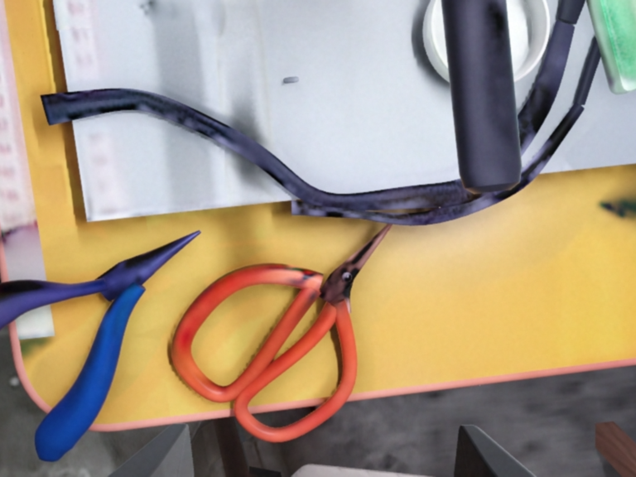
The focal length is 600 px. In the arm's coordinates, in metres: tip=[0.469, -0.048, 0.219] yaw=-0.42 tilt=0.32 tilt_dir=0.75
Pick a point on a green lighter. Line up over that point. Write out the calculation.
Green lighter: at (625, 21)
Going straight down, the gripper lands at: (280, 283)
Offset right in the image ≈ 0.147 m
Offset up in the image ≈ 0.114 m
Image right, in the arm's axes = (cos(yaw), sin(yaw)) = (cos(-0.42), sin(-0.42)) = (0.913, -0.408)
Image up, in the arm's axes = (-sin(yaw), cos(yaw)) = (0.408, 0.913)
Move = offset right × image right + offset up × image up = 0.147 × (0.913, -0.408) + 0.114 × (0.408, 0.913) = (0.181, 0.044) m
New position = tip + move = (0.469, -0.048) + (0.181, 0.044) = (0.650, -0.004) m
Length of the move = √(0.181² + 0.044²) = 0.186 m
Lined up already (within 0.02 m)? 0.186 ≥ 0.02, so no
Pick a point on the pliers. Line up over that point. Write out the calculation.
Pliers: at (125, 281)
Going straight down, the gripper lands at: (280, 283)
Offset right in the image ≈ -0.069 m
Offset up in the image ≈ 0.002 m
Image right, in the arm's axes = (cos(yaw), sin(yaw)) = (cos(-0.42), sin(-0.42)) = (0.913, -0.408)
Image up, in the arm's axes = (-sin(yaw), cos(yaw)) = (0.408, 0.913)
Move = offset right × image right + offset up × image up = -0.069 × (0.913, -0.408) + 0.002 × (0.408, 0.913) = (-0.062, 0.030) m
New position = tip + move = (0.469, -0.048) + (-0.062, 0.030) = (0.407, -0.018) m
Length of the move = √((-0.062)² + 0.030²) = 0.069 m
Lined up already (within 0.02 m)? 0.069 ≥ 0.02, so no
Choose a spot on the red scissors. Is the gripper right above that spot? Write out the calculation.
Red scissors: at (185, 367)
Going straight down, the gripper lands at: (280, 283)
Offset right in the image ≈ -0.043 m
Offset up in the image ≈ -0.038 m
Image right, in the arm's axes = (cos(yaw), sin(yaw)) = (cos(-0.42), sin(-0.42)) = (0.913, -0.408)
Image up, in the arm's axes = (-sin(yaw), cos(yaw)) = (0.408, 0.913)
Move = offset right × image right + offset up × image up = -0.043 × (0.913, -0.408) + (-0.038) × (0.408, 0.913) = (-0.055, -0.017) m
New position = tip + move = (0.469, -0.048) + (-0.055, -0.017) = (0.414, -0.065) m
Length of the move = √((-0.055)² + (-0.017)²) = 0.058 m
Lined up (within 0.02 m)? 0.058 ≥ 0.02, so no
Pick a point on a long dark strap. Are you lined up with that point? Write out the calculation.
Long dark strap: at (75, 103)
Going straight down, the gripper lands at: (280, 283)
Offset right in the image ≈ -0.082 m
Offset up in the image ≈ 0.078 m
Image right, in the arm's axes = (cos(yaw), sin(yaw)) = (cos(-0.42), sin(-0.42)) = (0.913, -0.408)
Image up, in the arm's axes = (-sin(yaw), cos(yaw)) = (0.408, 0.913)
Move = offset right × image right + offset up × image up = -0.082 × (0.913, -0.408) + 0.078 × (0.408, 0.913) = (-0.043, 0.105) m
New position = tip + move = (0.469, -0.048) + (-0.043, 0.105) = (0.426, 0.057) m
Length of the move = √((-0.043)² + 0.105²) = 0.113 m
Lined up (within 0.02 m)? 0.113 ≥ 0.02, so no
